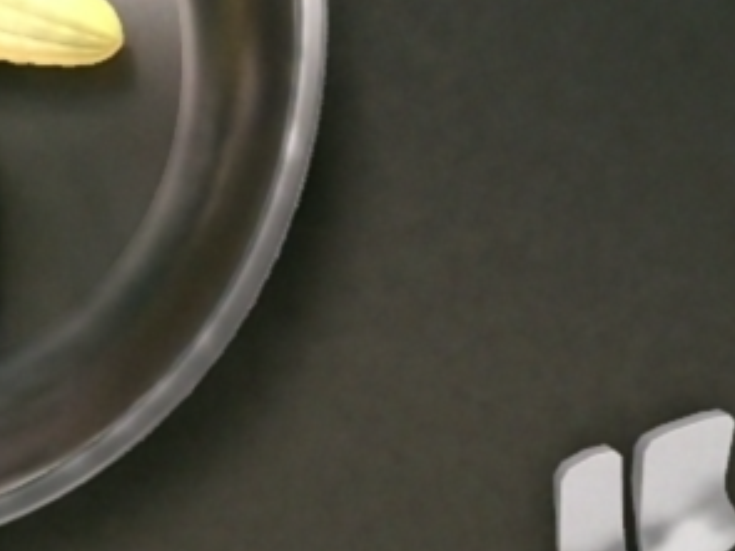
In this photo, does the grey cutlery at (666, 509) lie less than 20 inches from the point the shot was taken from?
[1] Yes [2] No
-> 1
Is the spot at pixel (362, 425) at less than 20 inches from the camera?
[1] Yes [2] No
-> 1
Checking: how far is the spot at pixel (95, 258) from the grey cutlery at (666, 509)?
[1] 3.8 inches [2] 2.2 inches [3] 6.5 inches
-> 3
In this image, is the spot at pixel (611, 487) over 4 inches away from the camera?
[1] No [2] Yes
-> 2
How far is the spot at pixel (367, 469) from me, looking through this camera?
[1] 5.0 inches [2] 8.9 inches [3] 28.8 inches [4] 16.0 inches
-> 2
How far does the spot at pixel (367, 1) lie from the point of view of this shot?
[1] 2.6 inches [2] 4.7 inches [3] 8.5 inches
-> 3
